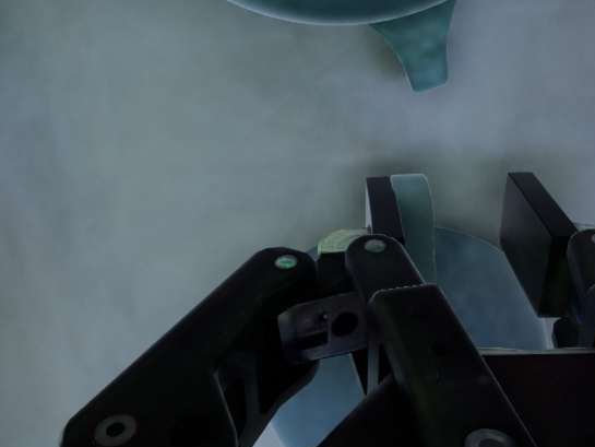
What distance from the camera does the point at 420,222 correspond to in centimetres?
14.8

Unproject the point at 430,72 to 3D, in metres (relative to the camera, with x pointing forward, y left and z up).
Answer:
(0.133, -0.030, 0.034)

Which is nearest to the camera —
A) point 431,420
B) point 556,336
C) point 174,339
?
point 431,420

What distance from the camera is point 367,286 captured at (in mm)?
111

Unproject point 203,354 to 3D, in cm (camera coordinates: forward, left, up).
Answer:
(9.4, 1.4, -2.0)

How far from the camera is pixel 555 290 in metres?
0.134

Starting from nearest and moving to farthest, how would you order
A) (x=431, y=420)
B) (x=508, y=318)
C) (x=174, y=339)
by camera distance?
(x=431, y=420) < (x=174, y=339) < (x=508, y=318)

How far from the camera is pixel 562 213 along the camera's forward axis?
0.137 meters

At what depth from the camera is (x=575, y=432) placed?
8.0cm

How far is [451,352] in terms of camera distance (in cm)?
8.6

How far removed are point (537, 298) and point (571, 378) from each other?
51 mm

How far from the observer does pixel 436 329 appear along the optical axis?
9.1 cm

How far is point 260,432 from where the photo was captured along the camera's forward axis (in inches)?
4.46

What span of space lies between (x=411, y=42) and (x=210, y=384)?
7.9cm

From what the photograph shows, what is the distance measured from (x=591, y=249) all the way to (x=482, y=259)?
6.4 cm

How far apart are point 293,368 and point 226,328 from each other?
0.028 m

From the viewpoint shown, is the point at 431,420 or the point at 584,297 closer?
the point at 431,420

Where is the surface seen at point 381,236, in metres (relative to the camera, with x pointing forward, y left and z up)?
(0.127, -0.018, -0.003)

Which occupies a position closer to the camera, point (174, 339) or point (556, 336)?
point (174, 339)

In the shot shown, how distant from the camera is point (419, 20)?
120 mm

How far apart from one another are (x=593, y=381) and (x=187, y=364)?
60 mm

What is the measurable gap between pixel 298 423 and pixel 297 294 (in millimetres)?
78

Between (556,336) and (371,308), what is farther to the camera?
(556,336)
